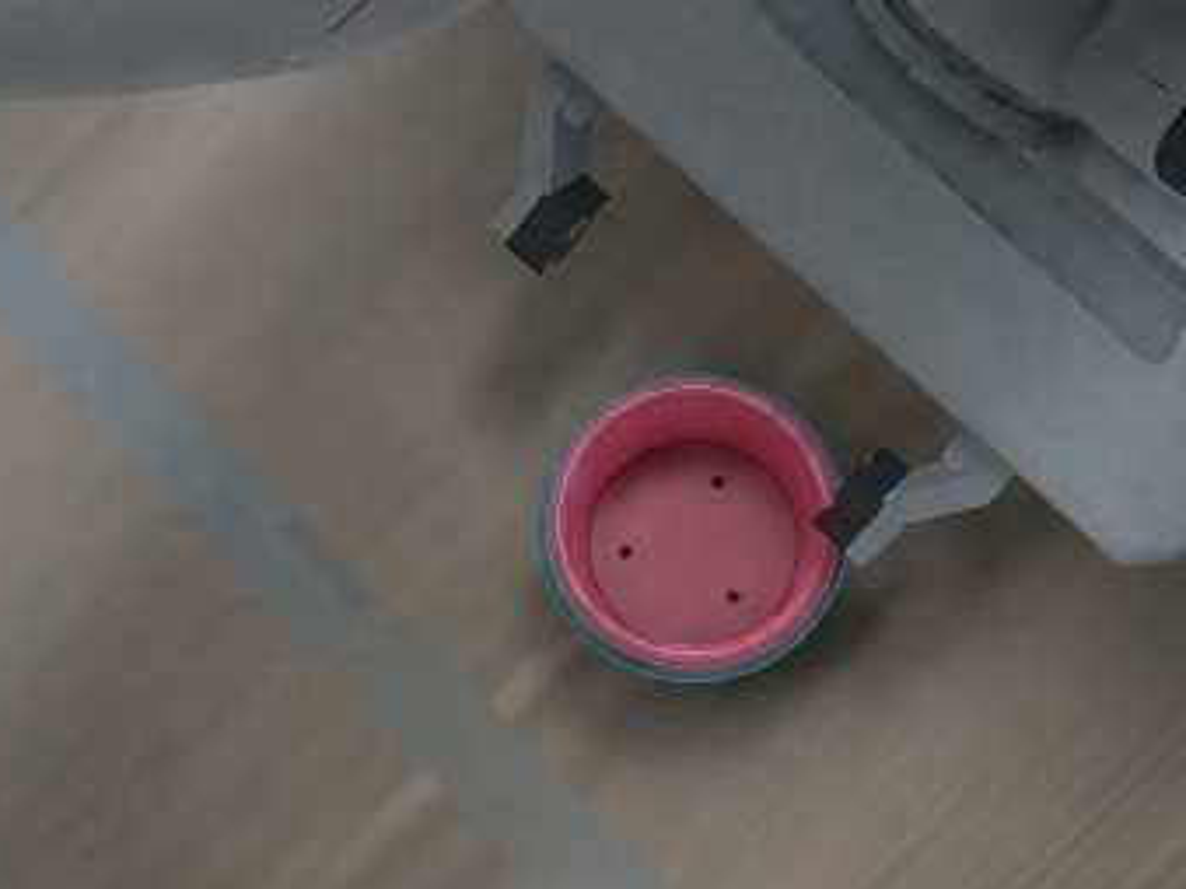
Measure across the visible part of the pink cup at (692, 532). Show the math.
Actual size: about 6.2 cm
Endpoints: (692, 378), (692, 668)
Size in the image = 668 - 378 = 290 px
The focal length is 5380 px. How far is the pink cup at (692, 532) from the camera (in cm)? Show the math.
Distance = focal length * actual size / size in the image = 5380 * 6.2 / 290 = 115.0 cm
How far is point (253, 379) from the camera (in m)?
1.20
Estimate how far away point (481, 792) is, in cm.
118.5
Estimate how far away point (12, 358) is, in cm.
120.4
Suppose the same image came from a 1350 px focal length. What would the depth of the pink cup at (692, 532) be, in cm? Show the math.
Distance = focal length * actual size / size in the image = 1350 * 6.2 / 290 = 28.9 cm
